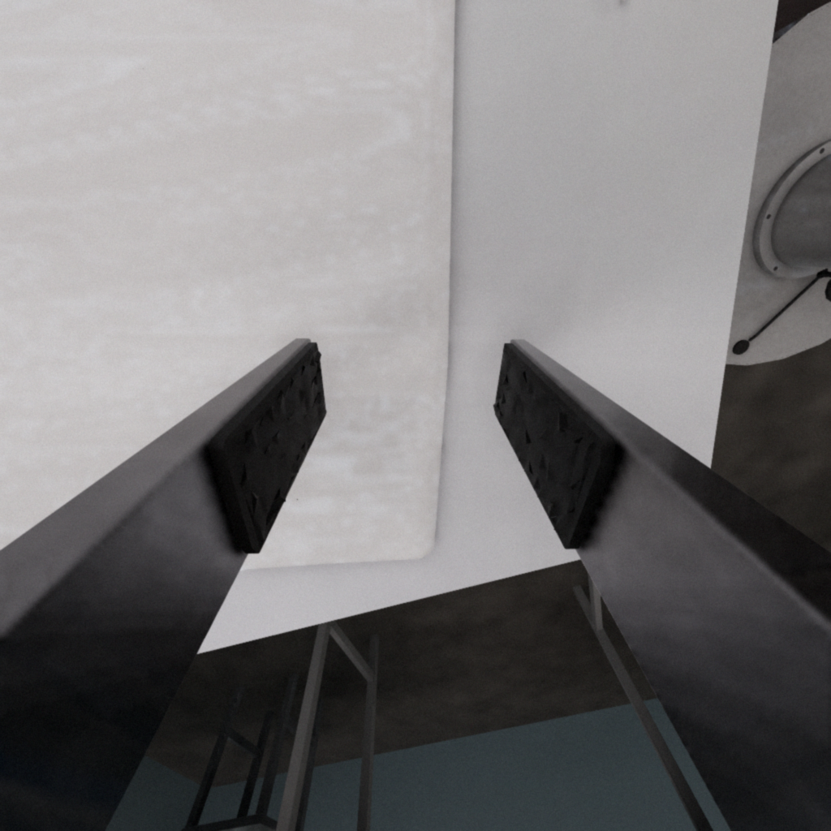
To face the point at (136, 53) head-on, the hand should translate 2.7 inches left and 3.0 inches up.
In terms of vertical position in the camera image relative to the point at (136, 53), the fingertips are further down.
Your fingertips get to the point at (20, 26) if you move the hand 3.7 inches left, 3.2 inches up and 1.1 inches forward.
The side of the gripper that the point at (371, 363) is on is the left.
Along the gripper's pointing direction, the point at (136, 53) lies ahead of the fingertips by 1.1 inches.
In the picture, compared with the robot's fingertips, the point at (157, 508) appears lower.
